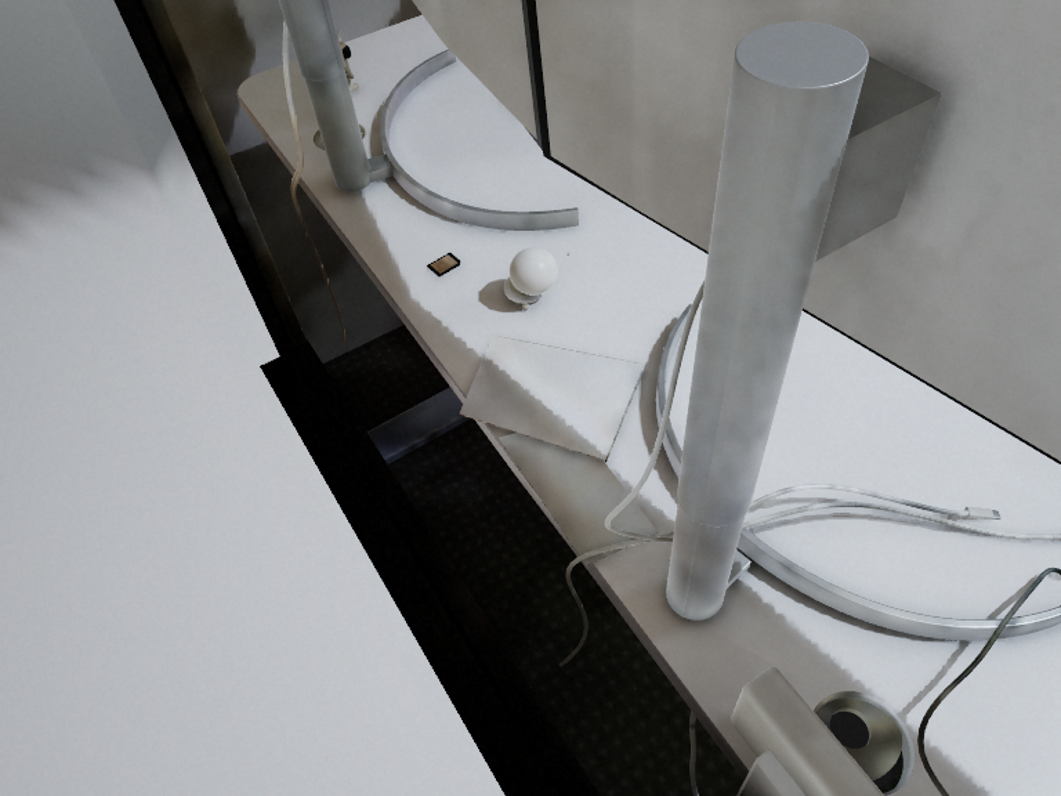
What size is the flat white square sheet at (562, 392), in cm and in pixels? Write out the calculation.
Physical span ≈ 15.0 cm
Edge pixels: (479, 366), (626, 413)
Span in pixels = sqrt((626 - 479)^2 + (413 - 366)^2) = 154 px
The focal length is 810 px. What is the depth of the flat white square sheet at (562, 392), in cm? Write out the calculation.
Depth = focal length * physical span / span in pixels = 810 * 15.0 / 154 = 78.9 cm
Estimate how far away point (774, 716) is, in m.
0.50
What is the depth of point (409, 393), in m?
1.82
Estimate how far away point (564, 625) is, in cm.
145.5
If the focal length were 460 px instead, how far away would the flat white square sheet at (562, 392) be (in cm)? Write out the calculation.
Depth = focal length * physical span / span in pixels = 460 * 15.0 / 154 = 44.8 cm
